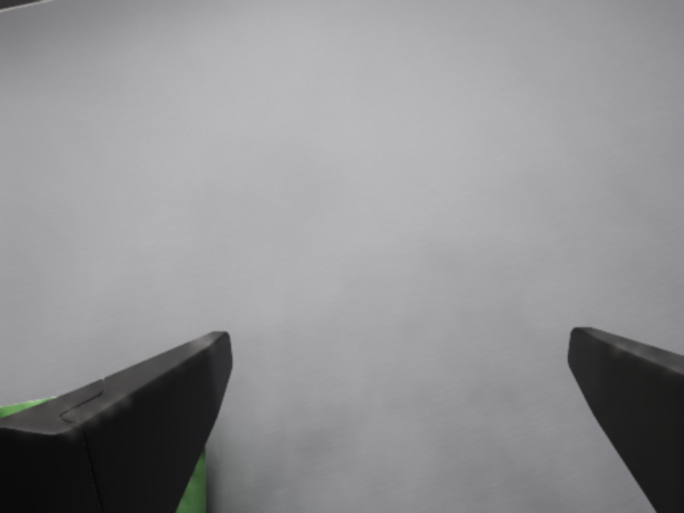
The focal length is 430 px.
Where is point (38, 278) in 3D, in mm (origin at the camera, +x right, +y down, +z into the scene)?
(-147, 11, 206)

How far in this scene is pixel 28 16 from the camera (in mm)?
318

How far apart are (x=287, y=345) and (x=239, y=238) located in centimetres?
6.1

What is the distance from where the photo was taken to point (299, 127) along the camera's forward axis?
0.246m

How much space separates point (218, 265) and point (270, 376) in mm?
61

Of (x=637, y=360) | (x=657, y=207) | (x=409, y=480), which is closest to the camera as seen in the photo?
(x=637, y=360)

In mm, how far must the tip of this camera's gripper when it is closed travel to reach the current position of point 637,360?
51

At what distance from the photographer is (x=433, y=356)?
0.582ft

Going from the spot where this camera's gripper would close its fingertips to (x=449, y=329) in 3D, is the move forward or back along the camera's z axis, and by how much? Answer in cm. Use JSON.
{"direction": "forward", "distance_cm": 7.3}

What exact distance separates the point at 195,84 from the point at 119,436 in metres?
0.251

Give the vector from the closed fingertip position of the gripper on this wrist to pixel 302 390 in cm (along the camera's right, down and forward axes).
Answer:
(-3.0, 3.0, 6.3)

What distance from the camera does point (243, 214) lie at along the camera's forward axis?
0.218 metres

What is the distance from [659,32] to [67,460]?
1.187 feet

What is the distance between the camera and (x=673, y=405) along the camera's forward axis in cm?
7.4

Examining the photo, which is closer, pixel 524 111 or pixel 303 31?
pixel 524 111

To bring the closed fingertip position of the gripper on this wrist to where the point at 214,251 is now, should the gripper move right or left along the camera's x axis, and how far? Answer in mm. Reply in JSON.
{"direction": "left", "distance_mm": 76}

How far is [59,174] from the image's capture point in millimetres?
238

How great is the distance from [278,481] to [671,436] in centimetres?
12.7

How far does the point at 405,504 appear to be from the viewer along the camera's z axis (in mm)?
152

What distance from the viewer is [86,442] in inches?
2.39

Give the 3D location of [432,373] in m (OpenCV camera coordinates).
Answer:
(0.037, 0.048, 0.174)

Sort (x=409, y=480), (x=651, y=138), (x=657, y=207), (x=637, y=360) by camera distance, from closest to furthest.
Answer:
(x=637, y=360), (x=409, y=480), (x=657, y=207), (x=651, y=138)

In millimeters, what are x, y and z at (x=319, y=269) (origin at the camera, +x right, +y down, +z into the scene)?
(-10, 6, 200)

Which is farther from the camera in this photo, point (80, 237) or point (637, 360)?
point (80, 237)

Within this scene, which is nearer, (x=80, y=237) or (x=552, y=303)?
(x=552, y=303)

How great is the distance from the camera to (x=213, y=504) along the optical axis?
0.509ft

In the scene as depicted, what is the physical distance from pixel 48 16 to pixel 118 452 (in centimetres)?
37.2
